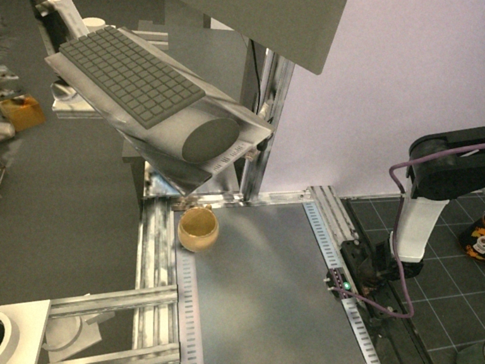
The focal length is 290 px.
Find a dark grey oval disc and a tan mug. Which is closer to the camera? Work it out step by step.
Dark grey oval disc: at (213, 145), depth ≈ 40.7 cm
Tan mug: at (191, 231), depth ≈ 74.9 cm
Depths: 40.7 < 74.9
Answer: dark grey oval disc
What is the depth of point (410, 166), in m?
0.491
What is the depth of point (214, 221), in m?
0.731
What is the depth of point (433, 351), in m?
0.640
